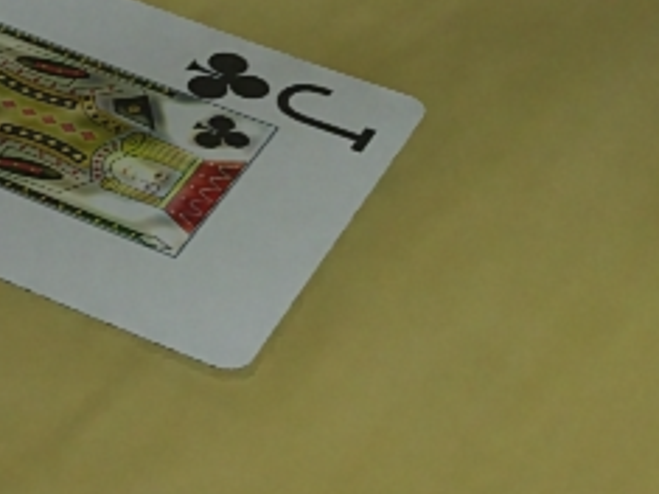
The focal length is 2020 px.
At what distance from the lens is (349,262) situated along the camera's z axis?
0.255 m

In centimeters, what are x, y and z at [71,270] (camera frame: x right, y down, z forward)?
(-3.1, 0.3, 24.3)

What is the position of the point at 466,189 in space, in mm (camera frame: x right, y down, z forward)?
(18, -8, 270)

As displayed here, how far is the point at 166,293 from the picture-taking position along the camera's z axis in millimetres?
242

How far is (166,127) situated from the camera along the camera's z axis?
0.268 meters

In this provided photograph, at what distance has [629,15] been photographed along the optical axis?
1.016 feet

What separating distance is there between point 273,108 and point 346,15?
2.9 cm

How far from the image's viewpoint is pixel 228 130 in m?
0.269

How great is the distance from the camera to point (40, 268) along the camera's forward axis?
24.2 centimetres

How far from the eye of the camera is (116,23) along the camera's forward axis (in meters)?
0.284

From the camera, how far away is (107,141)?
26.3cm

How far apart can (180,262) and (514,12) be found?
0.083 metres

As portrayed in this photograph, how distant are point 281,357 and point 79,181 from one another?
38mm

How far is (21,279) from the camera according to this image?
0.788ft

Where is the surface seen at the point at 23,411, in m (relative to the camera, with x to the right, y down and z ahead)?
(-0.034, 0.019, 0.225)
